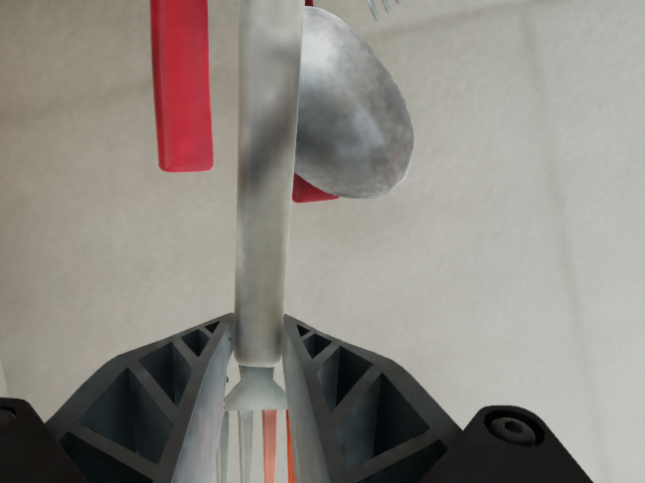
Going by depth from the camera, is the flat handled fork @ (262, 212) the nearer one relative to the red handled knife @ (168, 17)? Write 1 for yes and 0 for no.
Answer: 1
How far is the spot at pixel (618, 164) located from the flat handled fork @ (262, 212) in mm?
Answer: ~249 millimetres
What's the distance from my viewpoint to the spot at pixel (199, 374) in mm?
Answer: ~74 millimetres
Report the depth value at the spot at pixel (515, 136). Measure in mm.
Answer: ~278 millimetres
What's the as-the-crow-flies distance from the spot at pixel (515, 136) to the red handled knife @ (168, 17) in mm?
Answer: ~205 millimetres
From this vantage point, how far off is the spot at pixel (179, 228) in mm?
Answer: ~263 millimetres
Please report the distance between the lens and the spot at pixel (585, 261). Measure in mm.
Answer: ~288 millimetres
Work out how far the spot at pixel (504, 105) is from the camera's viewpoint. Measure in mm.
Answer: ~276 millimetres
